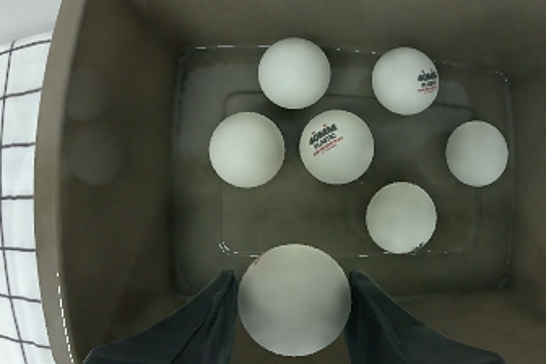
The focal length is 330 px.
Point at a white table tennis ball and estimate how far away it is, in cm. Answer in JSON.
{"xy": [309, 303], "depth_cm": 9.5}
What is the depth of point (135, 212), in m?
0.162
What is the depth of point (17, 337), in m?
0.191
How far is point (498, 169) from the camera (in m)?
0.167
